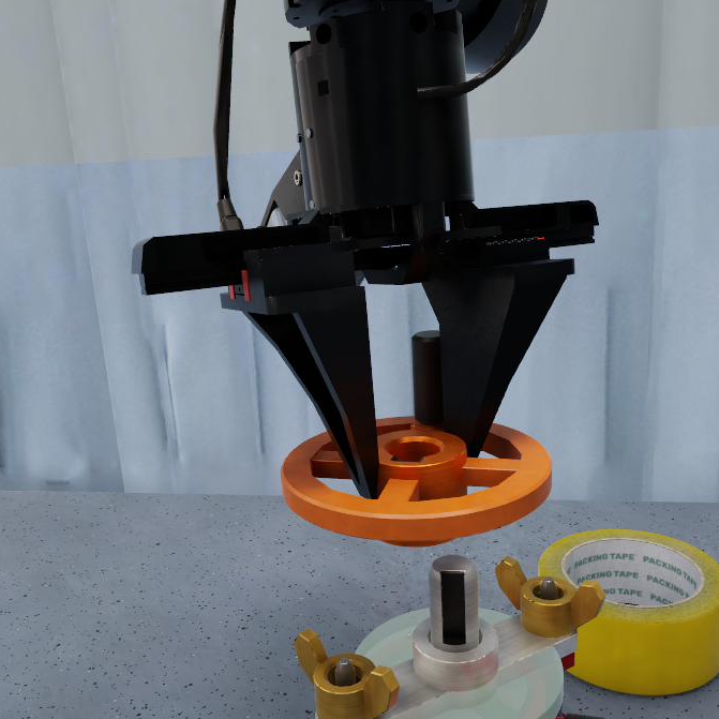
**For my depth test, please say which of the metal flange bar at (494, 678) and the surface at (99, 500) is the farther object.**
the surface at (99, 500)

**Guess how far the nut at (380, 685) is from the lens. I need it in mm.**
249 millimetres

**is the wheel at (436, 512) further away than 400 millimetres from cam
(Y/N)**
N

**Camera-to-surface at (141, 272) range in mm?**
217 millimetres

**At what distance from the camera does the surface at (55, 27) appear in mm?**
672 millimetres

